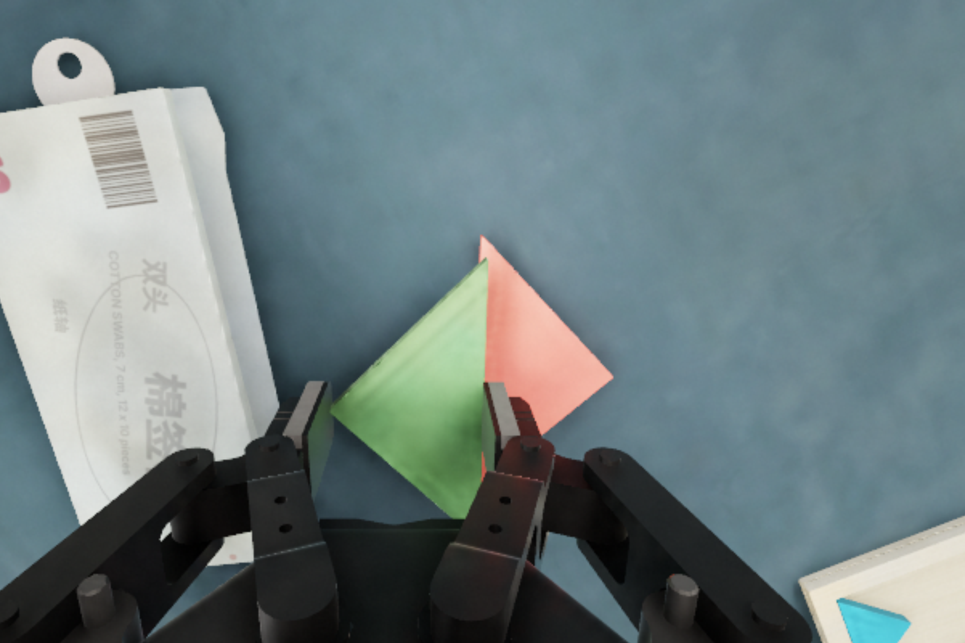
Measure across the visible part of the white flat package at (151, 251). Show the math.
Real size ≈ 8.6 cm
Edges: (1, 306), (237, 221)
Apparent size = √((237 - 1)² + (306 - 221)²) = 251 px
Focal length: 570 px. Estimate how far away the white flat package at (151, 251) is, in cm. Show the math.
Distance from the camera = focal length · real size / apparent size = 570 · 8.6 / 251 = 19.5 cm
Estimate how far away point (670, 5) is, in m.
0.177
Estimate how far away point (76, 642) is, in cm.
9.6
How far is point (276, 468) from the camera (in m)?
0.132
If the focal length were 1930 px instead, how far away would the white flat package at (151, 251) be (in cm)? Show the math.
Distance from the camera = focal length · real size / apparent size = 1930 · 8.6 / 251 = 66.1 cm
